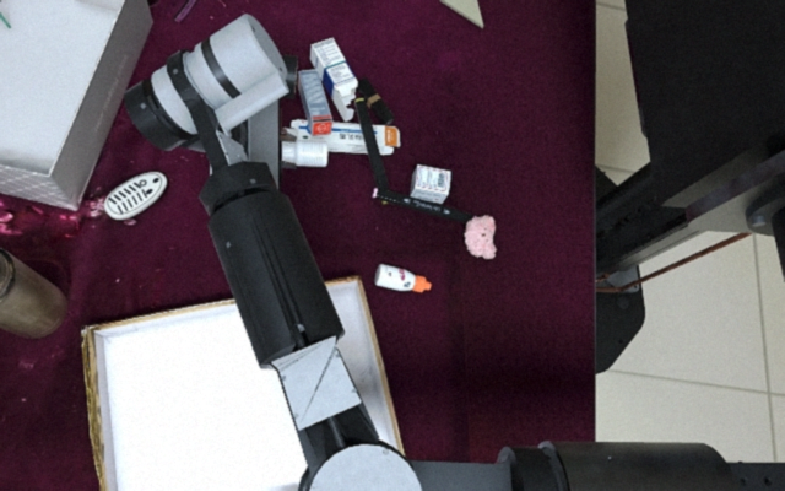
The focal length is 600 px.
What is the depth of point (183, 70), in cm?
44.7
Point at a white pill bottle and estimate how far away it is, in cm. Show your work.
Location: (312, 156)
Opposite edges: (294, 153), (327, 153)
Size in the image = 327 - 294 = 33 px
True size ≈ 4.2 cm
Distance from the camera = focal length × true size / size in the image = 600 × 4.2 / 33 = 76.4 cm
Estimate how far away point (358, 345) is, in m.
0.75
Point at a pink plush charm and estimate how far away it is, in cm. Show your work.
Location: (482, 244)
Opposite edges: (479, 217), (481, 255)
Size in the image = √((481 - 479)² + (255 - 217)²) = 38 px
True size ≈ 5.1 cm
Distance from the camera = focal length × true size / size in the image = 600 × 5.1 / 38 = 80.5 cm
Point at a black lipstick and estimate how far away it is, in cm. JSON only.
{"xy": [372, 93], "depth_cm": 84.7}
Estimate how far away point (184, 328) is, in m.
0.72
